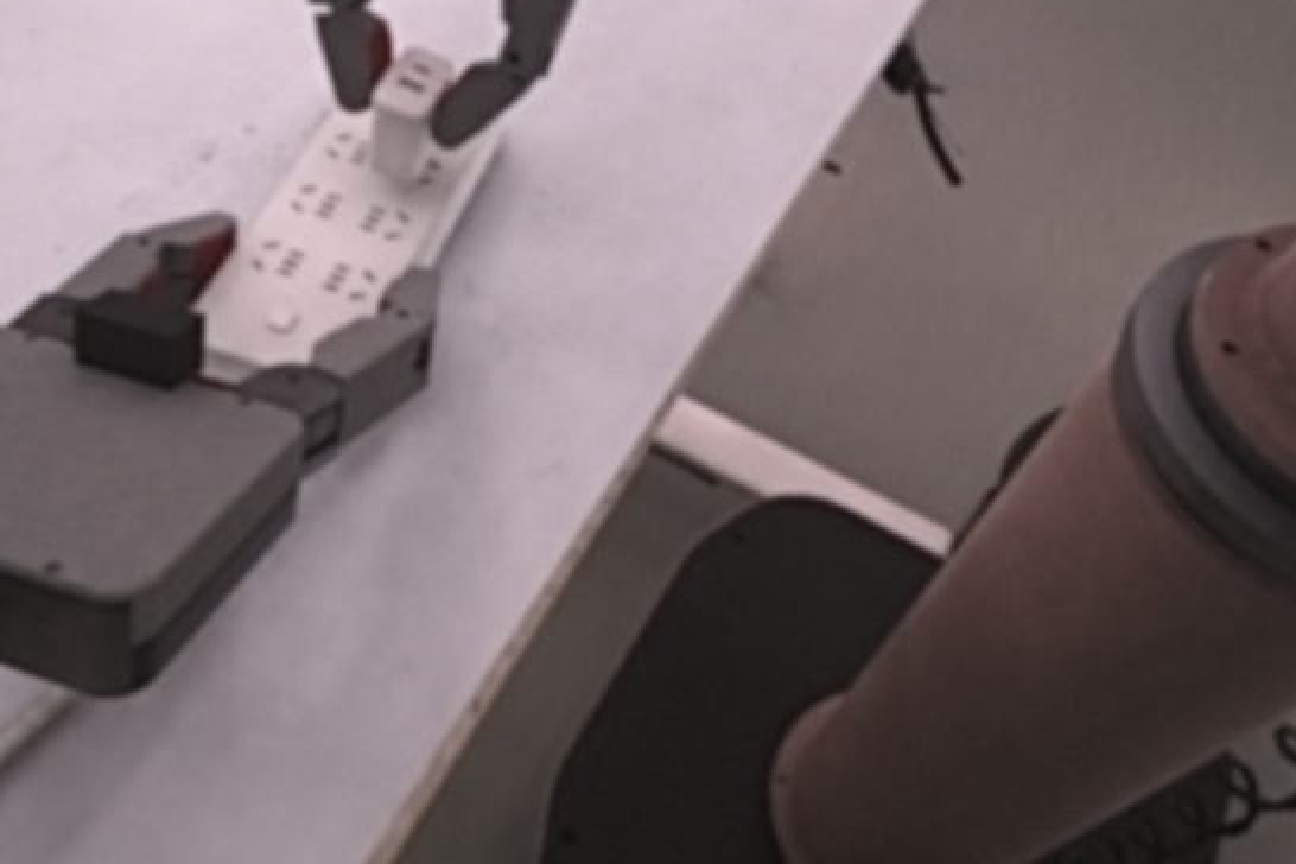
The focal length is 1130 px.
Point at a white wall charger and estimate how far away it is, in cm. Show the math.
Pixel: (411, 112)
Endpoints: (389, 177), (423, 47)
Size in pixels = √((423 - 389)² + (177 - 47)²) = 134 px
Real size ≈ 6.8 cm
Depth = focal length × real size / size in pixels = 1130 × 6.8 / 134 = 57.3 cm
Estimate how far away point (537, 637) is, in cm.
124.7
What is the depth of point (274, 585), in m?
0.488
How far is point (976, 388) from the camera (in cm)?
150.6
